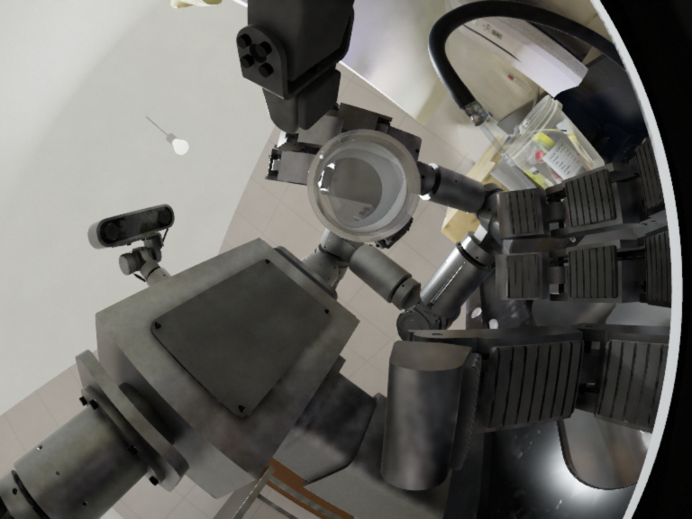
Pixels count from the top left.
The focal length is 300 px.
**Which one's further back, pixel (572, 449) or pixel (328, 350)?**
Pixel (328, 350)

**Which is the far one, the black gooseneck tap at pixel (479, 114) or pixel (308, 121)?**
The black gooseneck tap at pixel (479, 114)

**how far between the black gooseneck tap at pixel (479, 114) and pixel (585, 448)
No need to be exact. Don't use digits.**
Fifteen inches

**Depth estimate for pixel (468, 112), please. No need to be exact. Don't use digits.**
Ten inches

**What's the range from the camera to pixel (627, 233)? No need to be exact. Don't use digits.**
Fifteen inches

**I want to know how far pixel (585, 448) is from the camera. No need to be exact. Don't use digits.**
Nine inches

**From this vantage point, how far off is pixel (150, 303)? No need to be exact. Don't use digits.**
Eleven inches

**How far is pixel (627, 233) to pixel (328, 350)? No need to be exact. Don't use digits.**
Twenty-three inches

